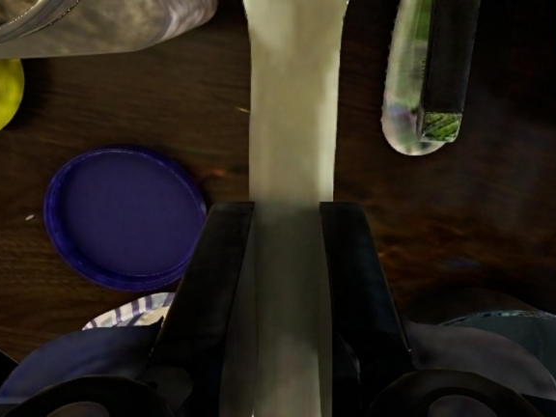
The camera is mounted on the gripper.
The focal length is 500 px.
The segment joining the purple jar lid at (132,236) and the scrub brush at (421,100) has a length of 20 centimeters.
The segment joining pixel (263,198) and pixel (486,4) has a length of 24 centimeters.
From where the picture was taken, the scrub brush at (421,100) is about 22 centimeters away.
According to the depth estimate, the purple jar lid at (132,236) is 32 centimeters from the camera.
